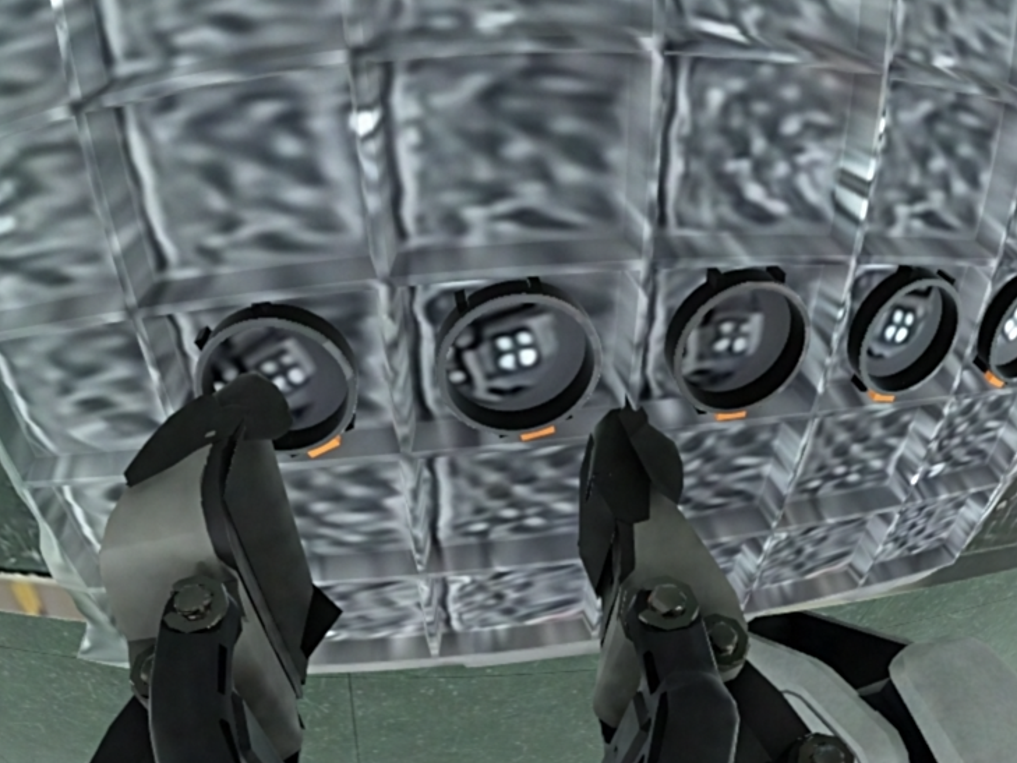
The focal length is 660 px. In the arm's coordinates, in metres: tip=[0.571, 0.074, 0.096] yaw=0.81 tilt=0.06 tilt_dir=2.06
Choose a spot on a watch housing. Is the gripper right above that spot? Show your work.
Watch housing: pixel (705, 357)
Spot straight below the gripper: (427, 303)
Error right in the image ≈ 0.084 m
Error up in the image ≈ -0.022 m
Image right, in the arm's axes = (cos(yaw), sin(yaw)) = (cos(0.81), sin(0.81)) = (0.689, 0.724)
Image up, in the arm's axes = (-sin(yaw), cos(yaw)) = (-0.724, 0.689)
Move = error right * image right + error up * image up = 0.084 * (0.689, 0.724) + (-0.022) * (-0.724, 0.689) = (0.074, 0.046) m
Goal = tip + move = (0.571, 0.074) + (0.074, 0.046) = (0.645, 0.120) m
Distance to move = sqrt(0.074^2 + 0.046^2) = 0.087 m
Lined up (within 0.02 m)? 0.087 >= 0.02, so no
